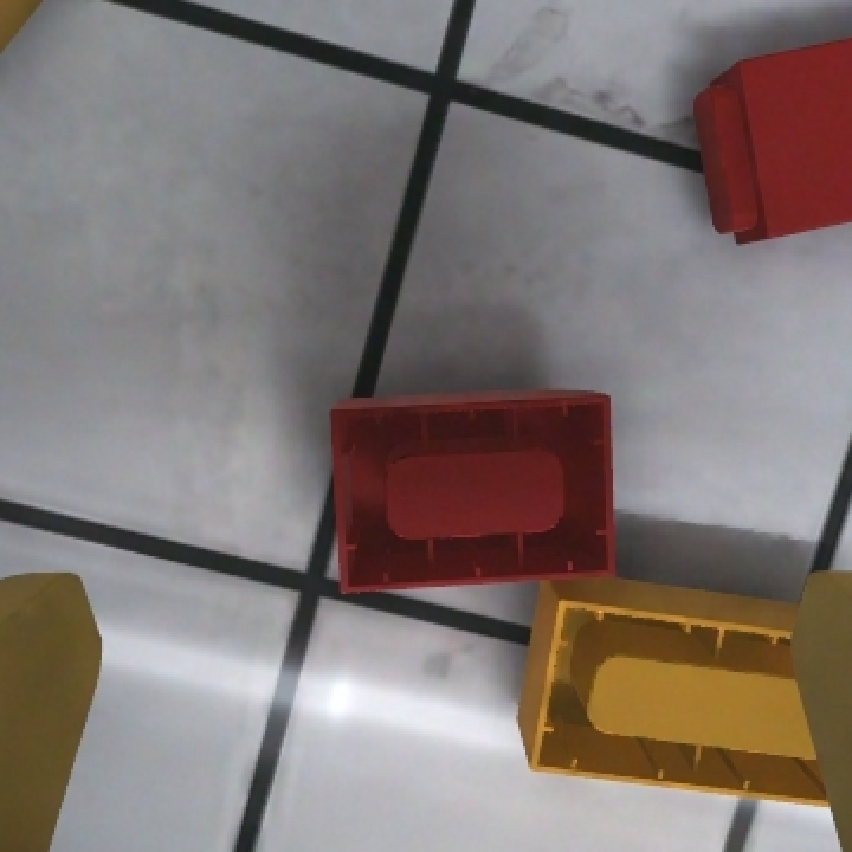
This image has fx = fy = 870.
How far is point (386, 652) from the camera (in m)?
0.175
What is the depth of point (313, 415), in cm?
16.9
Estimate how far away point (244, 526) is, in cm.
17.0
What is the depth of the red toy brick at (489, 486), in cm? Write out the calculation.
Real size ~ 4.8 cm
Edges: (334, 496), (612, 479)
Size in the image = sqrt((612 - 334)**2 + (496 - 479)**2) = 279 px
Distance from the camera = focal length * real size / size in the image = 870 * 4.8 / 279 = 15.0 cm
